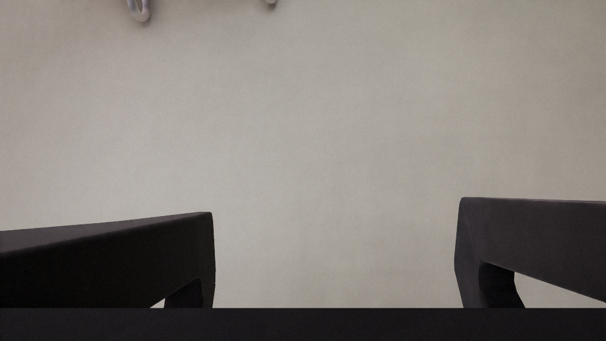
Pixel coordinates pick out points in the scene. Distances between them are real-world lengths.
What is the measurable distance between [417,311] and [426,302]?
0.594ft

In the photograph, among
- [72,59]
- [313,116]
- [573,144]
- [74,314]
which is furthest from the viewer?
[72,59]

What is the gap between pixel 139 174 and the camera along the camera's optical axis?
238 millimetres

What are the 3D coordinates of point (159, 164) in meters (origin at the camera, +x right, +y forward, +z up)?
(-0.056, 0.237, 0.002)

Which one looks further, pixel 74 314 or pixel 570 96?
pixel 570 96

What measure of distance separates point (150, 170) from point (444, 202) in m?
0.113

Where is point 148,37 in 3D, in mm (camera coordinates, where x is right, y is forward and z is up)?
(-64, 252, 55)

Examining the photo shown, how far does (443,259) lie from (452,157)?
0.118 feet

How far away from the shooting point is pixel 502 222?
8.6 cm

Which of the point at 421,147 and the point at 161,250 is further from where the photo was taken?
the point at 421,147

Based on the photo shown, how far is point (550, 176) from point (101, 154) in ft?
0.556

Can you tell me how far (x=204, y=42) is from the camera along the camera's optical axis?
0.807 feet

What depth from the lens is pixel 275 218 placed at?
22.2 centimetres

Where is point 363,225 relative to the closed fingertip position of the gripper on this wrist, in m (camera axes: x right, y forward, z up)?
(0.015, 0.103, -0.007)

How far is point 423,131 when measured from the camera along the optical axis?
0.218m

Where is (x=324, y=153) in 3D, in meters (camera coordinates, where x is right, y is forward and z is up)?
(0.008, 0.224, 0.006)

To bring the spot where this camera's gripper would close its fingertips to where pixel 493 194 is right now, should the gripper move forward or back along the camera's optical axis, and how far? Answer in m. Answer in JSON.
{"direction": "forward", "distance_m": 0.096}

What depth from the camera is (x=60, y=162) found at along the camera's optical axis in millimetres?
247

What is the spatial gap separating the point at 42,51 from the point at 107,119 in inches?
1.86

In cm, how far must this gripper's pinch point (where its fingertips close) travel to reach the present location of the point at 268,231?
11.2

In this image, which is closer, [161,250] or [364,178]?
[161,250]

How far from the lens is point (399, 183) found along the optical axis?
0.215 metres

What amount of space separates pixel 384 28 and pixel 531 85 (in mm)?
58

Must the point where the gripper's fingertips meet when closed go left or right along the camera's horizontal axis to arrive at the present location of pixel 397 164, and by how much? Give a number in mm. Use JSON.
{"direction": "right", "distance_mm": 28}

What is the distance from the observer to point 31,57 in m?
0.263

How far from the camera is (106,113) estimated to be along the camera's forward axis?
248 mm

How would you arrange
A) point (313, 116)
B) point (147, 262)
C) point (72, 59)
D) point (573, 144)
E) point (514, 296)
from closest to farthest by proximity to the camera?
point (147, 262) < point (514, 296) < point (573, 144) < point (313, 116) < point (72, 59)
